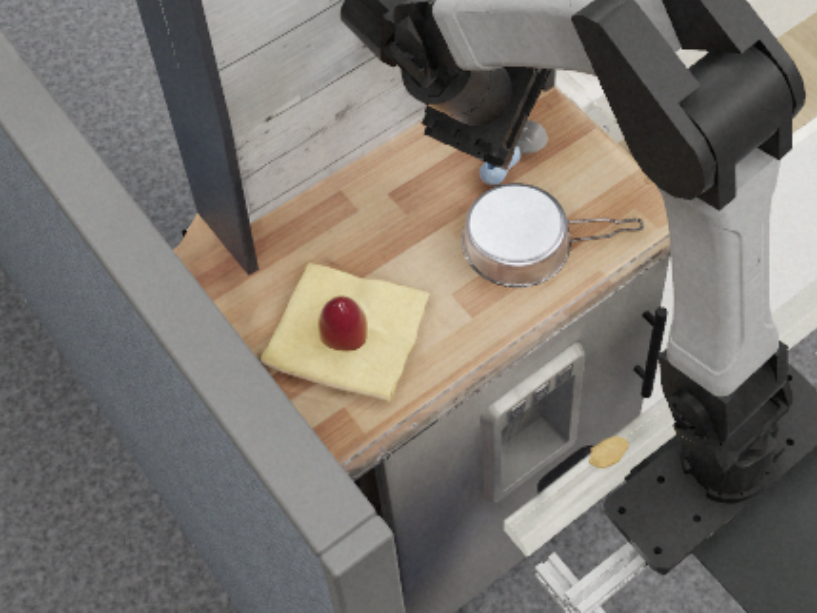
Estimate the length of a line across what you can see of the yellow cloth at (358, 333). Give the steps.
Physical size ≈ 11.4 cm
Edge pixels: (284, 312), (410, 349)
Apparent size = √((410 − 284)² + (349 − 312)²) = 131 px
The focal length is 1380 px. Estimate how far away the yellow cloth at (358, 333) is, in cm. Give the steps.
Distance = focal length × physical size / apparent size = 1380 × 11.4 / 131 = 120.1 cm
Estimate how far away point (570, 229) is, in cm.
123.6
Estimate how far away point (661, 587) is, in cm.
164.7
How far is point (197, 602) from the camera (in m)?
1.639
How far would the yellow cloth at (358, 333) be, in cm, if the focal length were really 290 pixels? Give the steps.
Distance = focal length × physical size / apparent size = 290 × 11.4 / 131 = 25.2 cm
